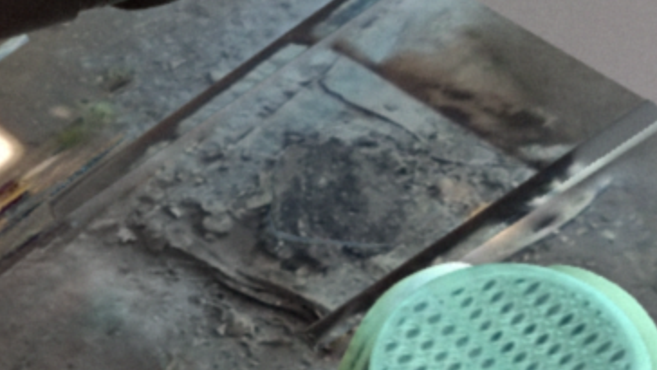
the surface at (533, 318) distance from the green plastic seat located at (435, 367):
0.4 feet
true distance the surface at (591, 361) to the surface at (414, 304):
0.6 feet
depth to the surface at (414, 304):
6.2 feet
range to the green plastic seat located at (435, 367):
6.1 feet
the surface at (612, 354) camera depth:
6.1 feet
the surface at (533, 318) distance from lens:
6.2 feet
